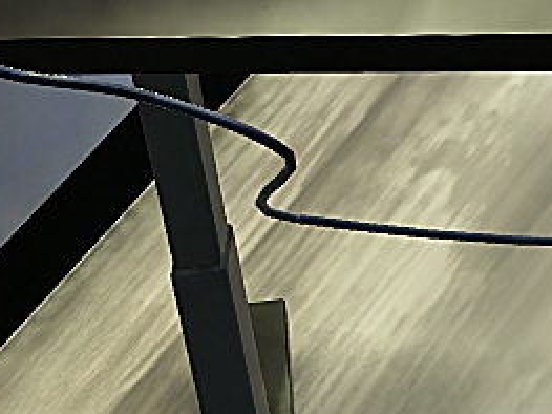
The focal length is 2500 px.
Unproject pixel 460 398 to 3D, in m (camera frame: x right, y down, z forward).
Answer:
(0.163, 0.168, 2.193)

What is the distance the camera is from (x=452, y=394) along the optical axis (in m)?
2.198

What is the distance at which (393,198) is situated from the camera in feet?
7.866

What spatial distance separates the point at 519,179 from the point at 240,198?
0.888 feet

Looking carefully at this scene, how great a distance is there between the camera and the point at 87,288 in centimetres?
235.6

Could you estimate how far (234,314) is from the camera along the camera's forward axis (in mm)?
1798

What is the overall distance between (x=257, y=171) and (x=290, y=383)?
354mm

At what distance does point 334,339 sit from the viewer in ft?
7.436

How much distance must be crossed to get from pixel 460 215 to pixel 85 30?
107.7 centimetres

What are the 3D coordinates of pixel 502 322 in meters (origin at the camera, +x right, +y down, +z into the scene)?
(0.205, 0.105, 2.256)

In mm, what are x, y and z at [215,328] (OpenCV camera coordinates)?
(-44, 88, 1804)

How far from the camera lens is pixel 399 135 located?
246.5cm

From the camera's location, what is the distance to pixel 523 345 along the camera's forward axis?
2232 mm

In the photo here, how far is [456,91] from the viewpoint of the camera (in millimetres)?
2504

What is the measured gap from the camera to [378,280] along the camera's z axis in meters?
2.316
